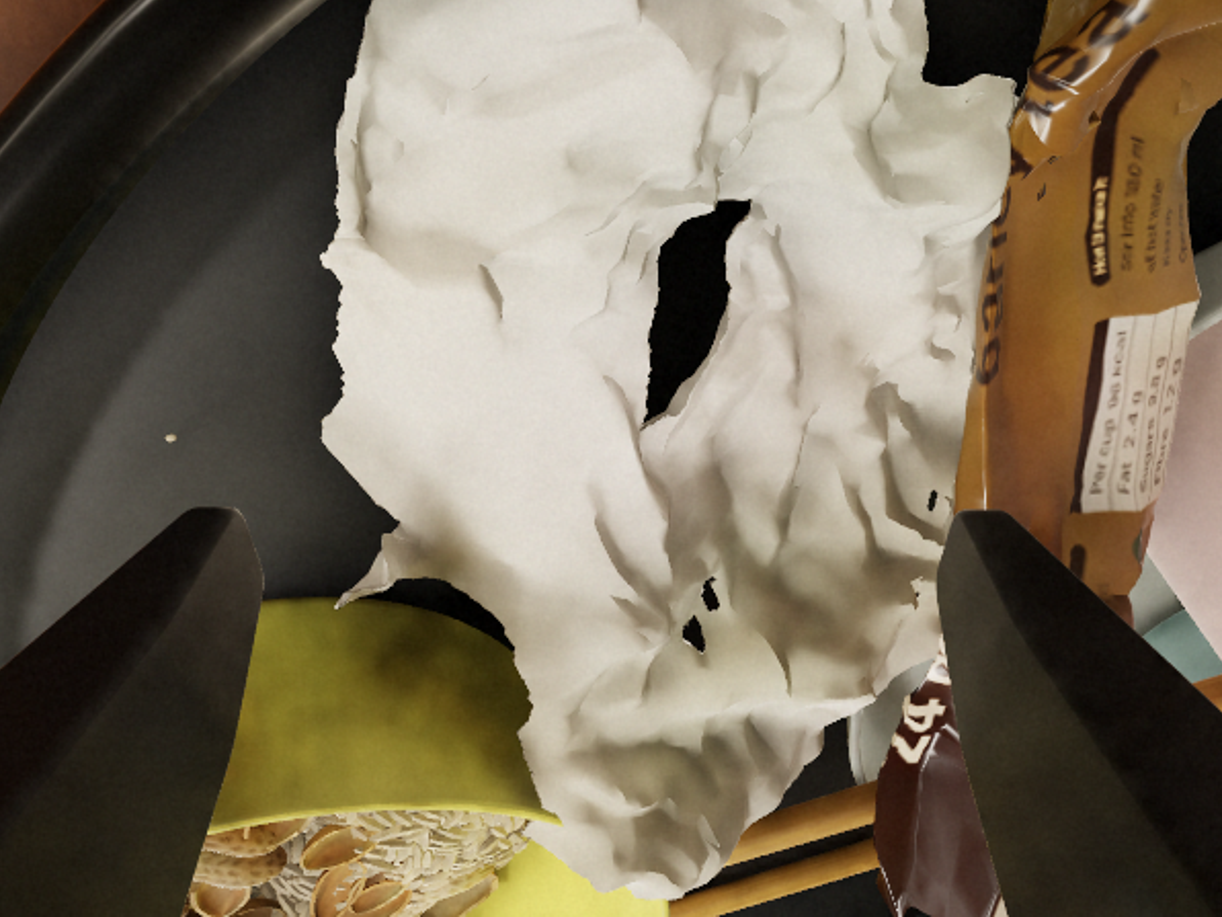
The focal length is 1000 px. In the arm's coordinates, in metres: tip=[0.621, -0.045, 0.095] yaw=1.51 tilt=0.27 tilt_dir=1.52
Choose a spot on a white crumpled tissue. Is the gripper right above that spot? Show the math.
White crumpled tissue: pixel (538, 191)
Where the gripper would land: (526, 338)
Offset right in the image ≈ 0.004 m
Offset up in the image ≈ 0.016 m
Image right, in the arm's axes = (cos(yaw), sin(yaw)) = (cos(1.51), sin(1.51)) = (0.061, 0.998)
Image up, in the arm's axes = (-sin(yaw), cos(yaw)) = (-0.998, 0.061)
Move = offset right × image right + offset up × image up = 0.004 × (0.061, 0.998) + 0.016 × (-0.998, 0.061) = (-0.016, 0.005) m
New position = tip + move = (0.621, -0.045) + (-0.016, 0.005) = (0.605, -0.040) m
Length of the move = √((-0.016)² + 0.005²) = 0.017 m
Lined up (within 0.02 m)? 0.017 < 0.02, so yes
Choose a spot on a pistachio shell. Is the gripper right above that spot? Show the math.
Pistachio shell: pixel (333, 854)
Where the gripper would land: (526, 338)
Offset right in the image ≈ -0.042 m
Offset up in the image ≈ -0.108 m
Image right, in the arm's axes = (cos(yaw), sin(yaw)) = (cos(1.51), sin(1.51)) = (0.061, 0.998)
Image up, in the arm's axes = (-sin(yaw), cos(yaw)) = (-0.998, 0.061)
Move = offset right × image right + offset up × image up = -0.042 × (0.061, 0.998) + (-0.108) × (-0.998, 0.061) = (0.105, -0.049) m
New position = tip + move = (0.621, -0.045) + (0.105, -0.049) = (0.726, -0.094) m
Length of the move = √(0.105² + (-0.049)²) = 0.116 m
Lined up (within 0.02 m)? 0.116 ≥ 0.02, so no
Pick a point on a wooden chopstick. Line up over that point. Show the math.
Wooden chopstick: pixel (728, 899)
Where the gripper would land: (526, 338)
Offset right in the image ≈ 0.045 m
Offset up in the image ≈ -0.205 m
Image right, in the arm's axes = (cos(yaw), sin(yaw)) = (cos(1.51), sin(1.51)) = (0.061, 0.998)
Image up, in the arm's axes = (-sin(yaw), cos(yaw)) = (-0.998, 0.061)
Move = offset right × image right + offset up × image up = 0.045 × (0.061, 0.998) + (-0.205) × (-0.998, 0.061) = (0.207, 0.032) m
New position = tip + move = (0.621, -0.045) + (0.207, 0.032) = (0.828, -0.013) m
Length of the move = √(0.207² + 0.032²) = 0.209 m
Lined up before the move (within 0.02 m)? 0.209 ≥ 0.02, so no
